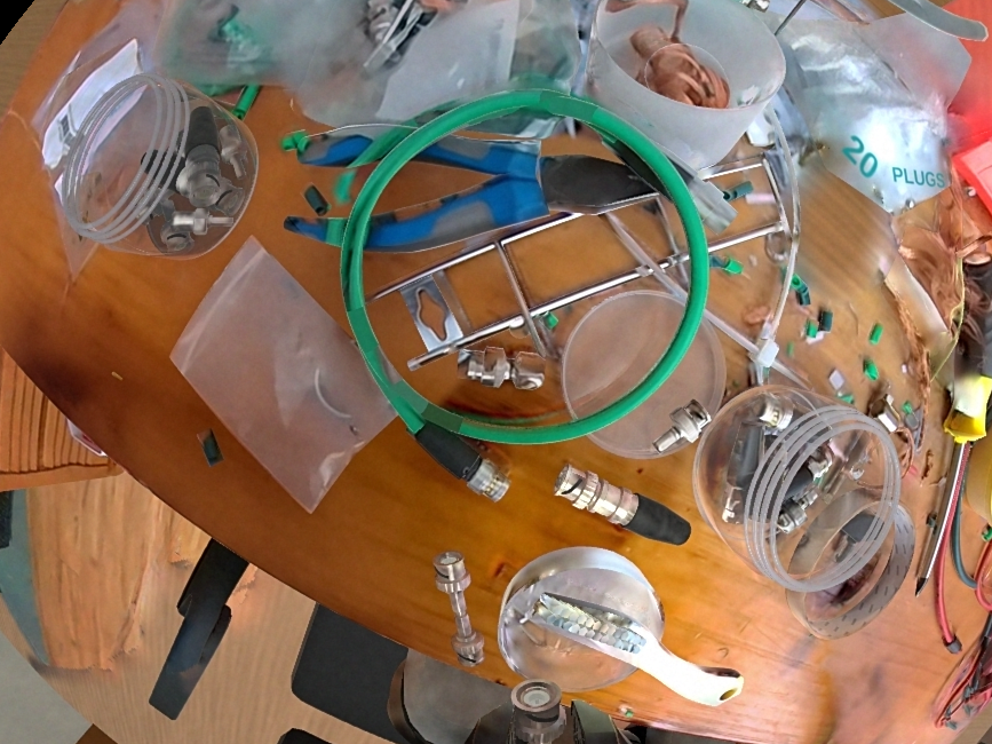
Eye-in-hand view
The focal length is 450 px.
From where the picture was taken, the screwdriver is about 0.152 meters away.
The lateral offset of the blue handled pliers near (492, 202) from the gripper fingertips is 0.015 meters left.
The gripper's remaining advance to be level with the blue handled pliers near (492, 202) is 0.035 meters.
Looking through the wrist camera, the vertical separation between the gripper's forward line and the screwdriver is 0.129 meters up.
Aligning the TCP with the screwdriver requires a shift to the right.
The gripper's vertical error to the blue handled pliers near (492, 202), expressed in its own frame, is 0.154 meters up.
The gap from the gripper tips to the clear adhesive tape roll is around 0.184 meters.
